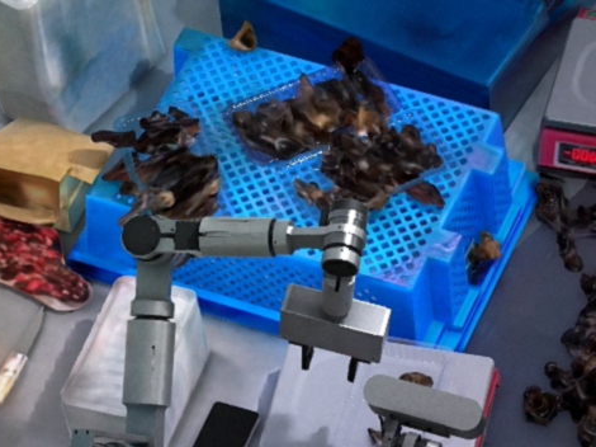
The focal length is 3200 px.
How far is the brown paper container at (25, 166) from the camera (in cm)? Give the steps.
Physical size ~ 15.8 cm
Edges: (13, 219), (36, 119)
Size in pixels = sqrt((36 - 13)**2 + (219 - 119)**2) = 103 px
Depth = focal length * physical size / size in pixels = 3200 * 15.8 / 103 = 490.9 cm
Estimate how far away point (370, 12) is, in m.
4.940
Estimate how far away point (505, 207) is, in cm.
482.0
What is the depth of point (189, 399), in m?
4.708
